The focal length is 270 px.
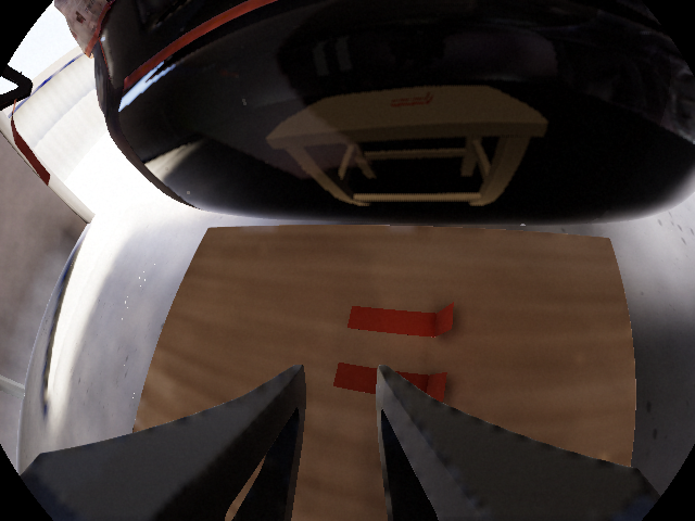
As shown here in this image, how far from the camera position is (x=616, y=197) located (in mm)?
210

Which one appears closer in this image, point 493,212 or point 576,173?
point 576,173

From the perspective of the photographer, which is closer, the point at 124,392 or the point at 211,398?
the point at 211,398

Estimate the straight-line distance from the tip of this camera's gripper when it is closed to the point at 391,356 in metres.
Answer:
0.084

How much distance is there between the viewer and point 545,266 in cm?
15.8

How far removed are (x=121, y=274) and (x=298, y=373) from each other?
1.686 metres

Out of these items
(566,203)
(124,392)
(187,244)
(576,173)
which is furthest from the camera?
(187,244)

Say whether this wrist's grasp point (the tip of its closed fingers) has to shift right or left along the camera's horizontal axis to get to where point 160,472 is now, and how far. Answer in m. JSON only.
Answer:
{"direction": "left", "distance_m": 0.018}

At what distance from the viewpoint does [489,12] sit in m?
0.114

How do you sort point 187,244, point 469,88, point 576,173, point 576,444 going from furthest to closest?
point 187,244 > point 576,173 > point 469,88 > point 576,444

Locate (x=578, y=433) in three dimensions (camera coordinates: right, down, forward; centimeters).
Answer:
(13.8, 10.4, 9.5)

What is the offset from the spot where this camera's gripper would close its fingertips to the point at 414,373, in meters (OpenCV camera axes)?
(0.042, 0.028, 0.066)

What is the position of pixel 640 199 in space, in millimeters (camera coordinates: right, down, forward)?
(392, -82, 202)

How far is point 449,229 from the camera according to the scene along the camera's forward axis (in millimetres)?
195

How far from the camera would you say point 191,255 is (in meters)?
1.038

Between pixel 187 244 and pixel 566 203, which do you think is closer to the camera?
pixel 566 203

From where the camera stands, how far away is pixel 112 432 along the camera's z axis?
660mm

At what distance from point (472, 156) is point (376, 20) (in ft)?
0.480

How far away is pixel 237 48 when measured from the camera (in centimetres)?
17.6

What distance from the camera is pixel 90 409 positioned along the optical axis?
2.426 ft

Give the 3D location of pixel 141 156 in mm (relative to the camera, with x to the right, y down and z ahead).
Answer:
(-352, -177, 346)

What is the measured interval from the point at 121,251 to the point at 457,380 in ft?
6.241

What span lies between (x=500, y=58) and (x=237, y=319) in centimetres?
28.6

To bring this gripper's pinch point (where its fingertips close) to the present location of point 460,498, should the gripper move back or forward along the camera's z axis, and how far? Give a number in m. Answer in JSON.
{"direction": "back", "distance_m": 0.063}

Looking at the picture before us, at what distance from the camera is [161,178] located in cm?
39.8

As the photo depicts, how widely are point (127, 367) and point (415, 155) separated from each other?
4.186ft

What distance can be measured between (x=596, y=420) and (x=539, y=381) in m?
0.054
